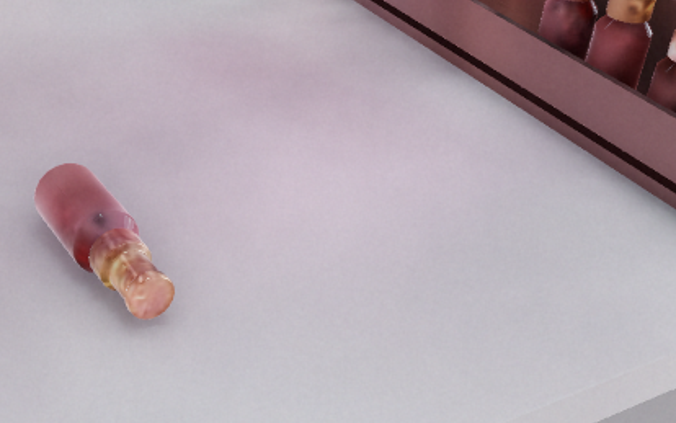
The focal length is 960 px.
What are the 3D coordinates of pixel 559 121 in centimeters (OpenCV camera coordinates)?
(7.9, -3.2, 34.6)

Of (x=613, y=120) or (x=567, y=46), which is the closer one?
(x=613, y=120)

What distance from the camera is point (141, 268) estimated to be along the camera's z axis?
0.236 meters

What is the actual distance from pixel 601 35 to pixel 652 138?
0.040 m

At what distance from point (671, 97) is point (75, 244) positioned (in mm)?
187

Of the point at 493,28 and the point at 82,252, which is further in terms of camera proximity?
the point at 493,28

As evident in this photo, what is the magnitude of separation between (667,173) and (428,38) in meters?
0.131

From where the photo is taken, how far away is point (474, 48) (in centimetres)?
37.8

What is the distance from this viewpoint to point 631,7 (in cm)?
31.5

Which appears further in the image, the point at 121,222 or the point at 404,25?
the point at 404,25

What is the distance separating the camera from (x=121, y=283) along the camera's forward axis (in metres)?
0.236

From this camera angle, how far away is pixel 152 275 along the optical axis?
233mm

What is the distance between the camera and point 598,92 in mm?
325

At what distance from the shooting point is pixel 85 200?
0.254 metres

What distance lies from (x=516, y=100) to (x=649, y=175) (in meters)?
0.067

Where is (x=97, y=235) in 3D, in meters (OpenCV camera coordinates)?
(-0.062, 0.006, 0.247)

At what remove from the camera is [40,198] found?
0.264m
